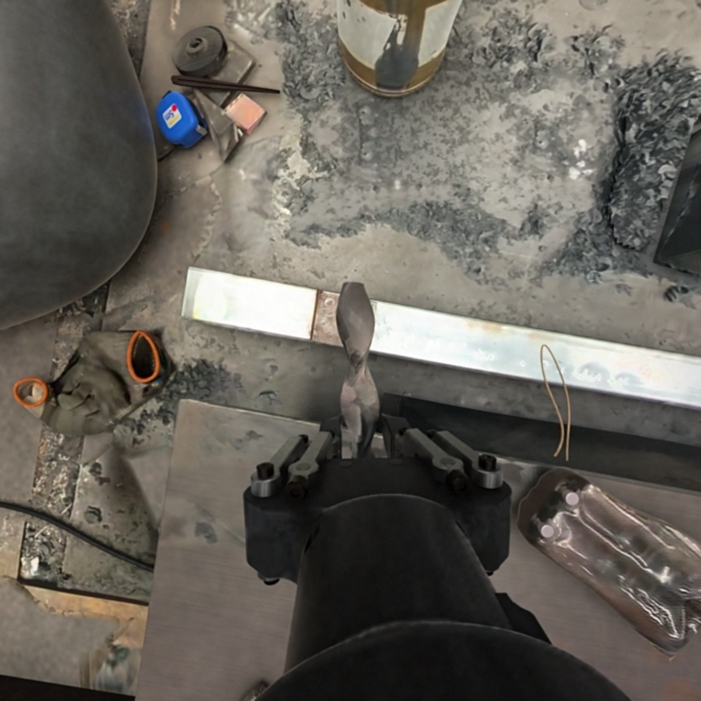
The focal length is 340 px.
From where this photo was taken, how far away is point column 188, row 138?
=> about 499mm
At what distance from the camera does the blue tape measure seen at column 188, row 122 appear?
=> about 482mm
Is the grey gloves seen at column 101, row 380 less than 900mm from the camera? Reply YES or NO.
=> YES
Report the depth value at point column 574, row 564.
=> about 254mm
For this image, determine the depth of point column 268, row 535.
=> about 107mm
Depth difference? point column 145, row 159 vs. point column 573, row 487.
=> about 180mm
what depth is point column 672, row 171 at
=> about 487mm
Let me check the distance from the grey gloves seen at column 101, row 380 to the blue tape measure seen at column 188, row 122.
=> about 391mm
